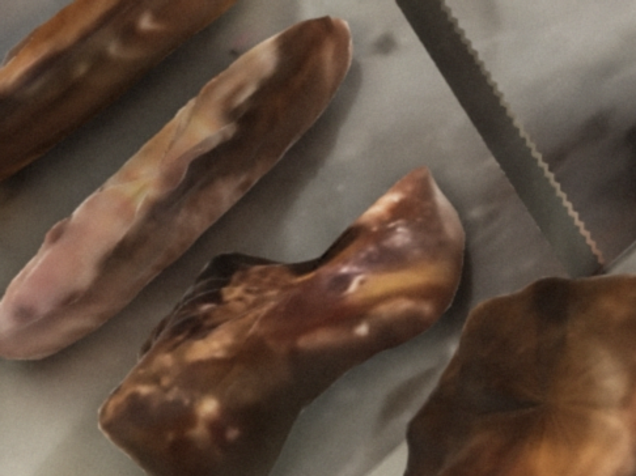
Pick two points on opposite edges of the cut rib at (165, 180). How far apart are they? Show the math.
Real span ≈ 4.2 cm
Endpoints: (138, 151), (209, 226)
Span in the image = √((209 - 138)² + (226 - 151)²) = 103 px
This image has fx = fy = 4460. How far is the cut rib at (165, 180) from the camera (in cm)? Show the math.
Distance from the camera = focal length · real span / span in the image = 4460 · 4.2 / 103 = 181.9 cm
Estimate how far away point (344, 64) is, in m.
1.813
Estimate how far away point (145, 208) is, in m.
1.775
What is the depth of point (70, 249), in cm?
177.6
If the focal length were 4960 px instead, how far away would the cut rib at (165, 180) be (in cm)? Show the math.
Distance from the camera = focal length · real span / span in the image = 4960 · 4.2 / 103 = 202.3 cm
